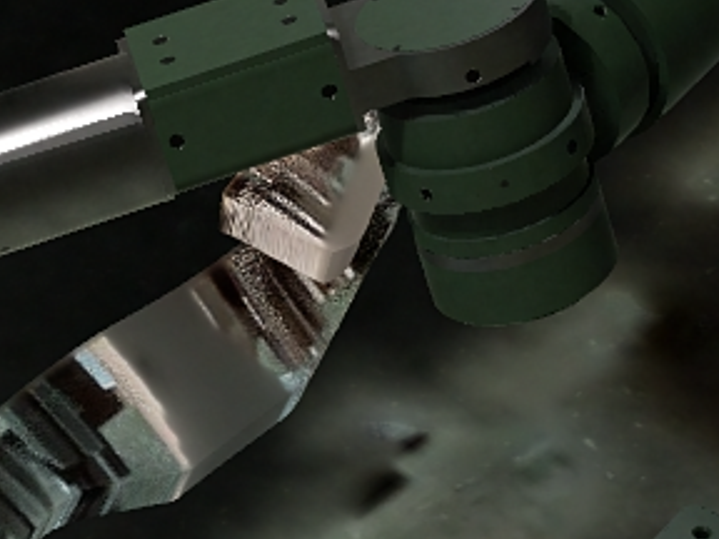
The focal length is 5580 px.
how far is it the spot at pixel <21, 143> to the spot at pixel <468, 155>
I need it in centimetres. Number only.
19
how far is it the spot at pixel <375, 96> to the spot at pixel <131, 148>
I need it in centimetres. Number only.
11
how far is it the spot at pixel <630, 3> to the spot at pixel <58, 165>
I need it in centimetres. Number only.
27
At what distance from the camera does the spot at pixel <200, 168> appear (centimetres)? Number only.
237
